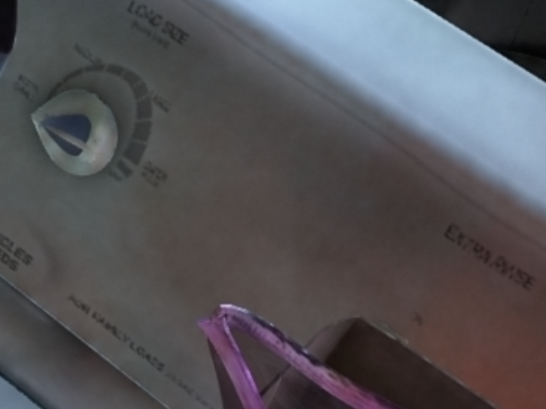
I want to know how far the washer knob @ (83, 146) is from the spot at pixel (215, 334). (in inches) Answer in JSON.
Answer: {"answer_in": 9.8}
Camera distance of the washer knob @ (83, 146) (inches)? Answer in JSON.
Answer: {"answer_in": 28.6}
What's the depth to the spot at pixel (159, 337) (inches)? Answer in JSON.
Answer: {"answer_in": 29.2}
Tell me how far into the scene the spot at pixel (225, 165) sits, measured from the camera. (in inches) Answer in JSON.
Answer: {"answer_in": 27.9}
